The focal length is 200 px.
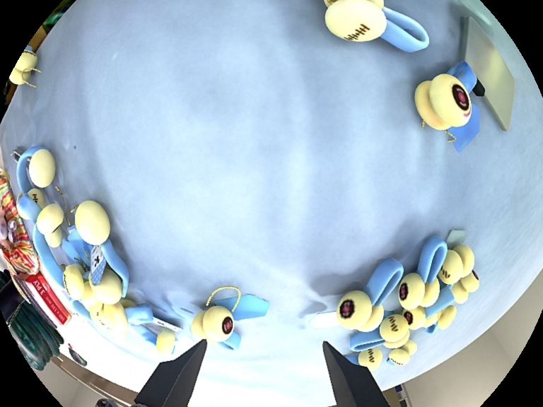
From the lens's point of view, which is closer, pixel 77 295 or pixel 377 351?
pixel 77 295

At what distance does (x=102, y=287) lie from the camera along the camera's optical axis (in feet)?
0.490

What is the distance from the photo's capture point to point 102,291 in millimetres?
147

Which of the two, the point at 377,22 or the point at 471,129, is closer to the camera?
the point at 377,22

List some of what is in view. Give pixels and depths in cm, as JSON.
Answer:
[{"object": "yellow blue accessory", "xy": [49, 172], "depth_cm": 12.6}, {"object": "pale yellow toy", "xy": [225, 314], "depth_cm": 18.7}]

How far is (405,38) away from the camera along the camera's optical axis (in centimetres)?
8.6

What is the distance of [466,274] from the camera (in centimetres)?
14.9

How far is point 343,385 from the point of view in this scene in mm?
55

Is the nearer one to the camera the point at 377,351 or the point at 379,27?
the point at 379,27

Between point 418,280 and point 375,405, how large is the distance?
7.04 inches

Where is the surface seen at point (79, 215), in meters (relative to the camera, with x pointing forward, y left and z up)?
(0.124, 0.176, -0.011)

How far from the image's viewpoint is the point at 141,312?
0.604 feet

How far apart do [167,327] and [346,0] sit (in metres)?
0.386

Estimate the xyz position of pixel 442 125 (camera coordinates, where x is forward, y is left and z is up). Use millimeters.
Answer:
(110, -136, 62)

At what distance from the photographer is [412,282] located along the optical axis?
170mm

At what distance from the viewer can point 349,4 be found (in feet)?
0.228

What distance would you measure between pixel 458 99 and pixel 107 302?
37.0 centimetres
